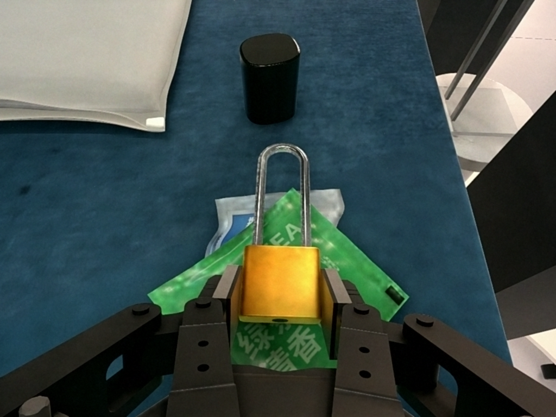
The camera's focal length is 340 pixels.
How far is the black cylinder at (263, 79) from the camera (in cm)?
22.5
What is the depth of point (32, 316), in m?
0.18
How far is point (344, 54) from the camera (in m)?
0.29
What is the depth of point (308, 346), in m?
0.16
